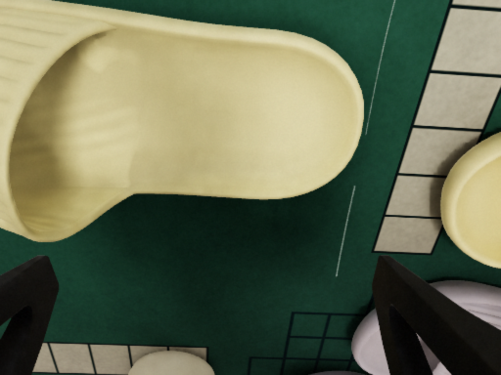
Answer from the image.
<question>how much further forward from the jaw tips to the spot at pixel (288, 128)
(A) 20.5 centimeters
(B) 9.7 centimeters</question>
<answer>(B)</answer>
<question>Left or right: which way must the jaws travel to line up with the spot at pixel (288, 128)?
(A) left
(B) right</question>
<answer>(B)</answer>
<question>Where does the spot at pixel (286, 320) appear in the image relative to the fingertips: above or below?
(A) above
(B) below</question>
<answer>(B)</answer>
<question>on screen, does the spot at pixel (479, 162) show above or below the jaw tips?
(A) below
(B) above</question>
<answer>(B)</answer>
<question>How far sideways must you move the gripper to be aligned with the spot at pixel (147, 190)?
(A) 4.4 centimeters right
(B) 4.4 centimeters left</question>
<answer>(B)</answer>
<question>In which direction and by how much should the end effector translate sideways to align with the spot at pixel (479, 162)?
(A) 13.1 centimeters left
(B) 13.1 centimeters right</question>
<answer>(B)</answer>
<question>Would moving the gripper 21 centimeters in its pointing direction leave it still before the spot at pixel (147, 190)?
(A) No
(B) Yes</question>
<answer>(A)</answer>
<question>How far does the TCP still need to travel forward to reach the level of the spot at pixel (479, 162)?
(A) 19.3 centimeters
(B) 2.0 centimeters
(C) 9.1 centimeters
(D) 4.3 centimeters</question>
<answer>(C)</answer>
